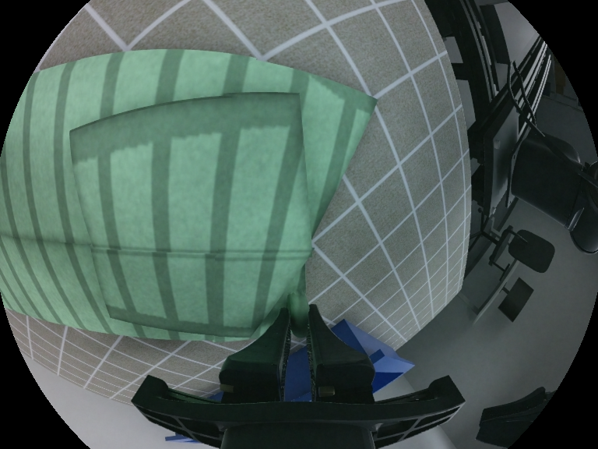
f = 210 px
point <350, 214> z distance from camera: 13 centimeters
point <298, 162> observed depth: 9 centimeters
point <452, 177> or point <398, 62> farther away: Point <452, 177>
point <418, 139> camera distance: 12 centimeters
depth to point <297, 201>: 9 centimeters
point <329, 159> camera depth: 9 centimeters
